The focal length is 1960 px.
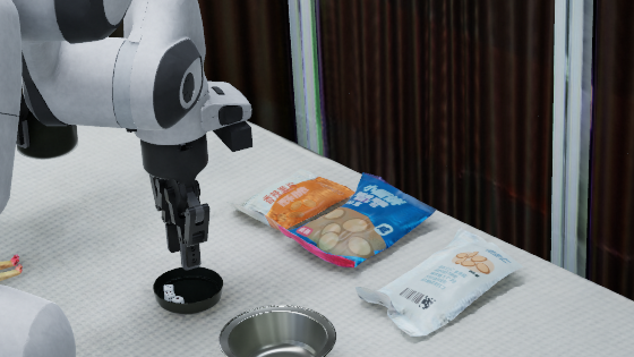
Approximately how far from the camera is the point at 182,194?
2199 mm

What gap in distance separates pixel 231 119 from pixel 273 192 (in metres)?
0.298

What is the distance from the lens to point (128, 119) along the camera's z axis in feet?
6.736

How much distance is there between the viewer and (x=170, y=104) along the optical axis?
2.043 meters

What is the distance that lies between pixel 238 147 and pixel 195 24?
16.1 centimetres

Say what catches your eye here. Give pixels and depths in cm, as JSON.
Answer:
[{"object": "white snack bag", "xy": [422, 288], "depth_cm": 227.3}, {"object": "black dice container", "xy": [195, 292], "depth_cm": 231.1}, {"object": "blue snack bag", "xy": [359, 220], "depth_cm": 238.3}]

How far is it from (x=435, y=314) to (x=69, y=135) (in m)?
0.509

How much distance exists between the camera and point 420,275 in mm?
2299

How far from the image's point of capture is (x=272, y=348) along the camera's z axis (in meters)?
2.203

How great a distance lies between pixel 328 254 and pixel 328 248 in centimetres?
1.9

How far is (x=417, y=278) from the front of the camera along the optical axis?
7.532ft

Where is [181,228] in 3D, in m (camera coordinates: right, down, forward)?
(-0.154, 0.057, 2.232)

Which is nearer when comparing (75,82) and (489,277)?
(75,82)

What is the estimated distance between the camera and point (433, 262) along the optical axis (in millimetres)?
2325

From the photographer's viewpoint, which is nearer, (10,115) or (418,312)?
(10,115)

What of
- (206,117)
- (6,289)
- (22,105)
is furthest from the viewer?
(22,105)

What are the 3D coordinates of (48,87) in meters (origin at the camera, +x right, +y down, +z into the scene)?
(-0.281, -0.095, 2.045)

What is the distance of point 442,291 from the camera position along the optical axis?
7.404 feet
